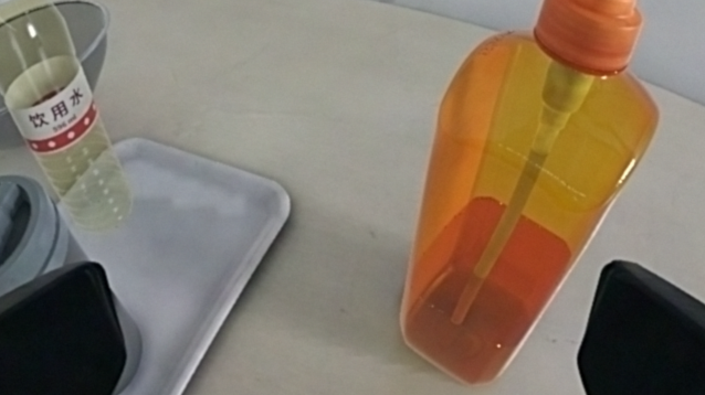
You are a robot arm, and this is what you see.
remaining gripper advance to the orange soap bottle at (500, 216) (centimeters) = 10
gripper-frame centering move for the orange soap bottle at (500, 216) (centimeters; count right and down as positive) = (5, 3)
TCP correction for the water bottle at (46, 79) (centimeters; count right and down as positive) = (-20, -3)
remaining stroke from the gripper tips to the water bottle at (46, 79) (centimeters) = 18
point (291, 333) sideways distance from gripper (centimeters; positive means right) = -6
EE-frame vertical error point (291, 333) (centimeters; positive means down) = 15
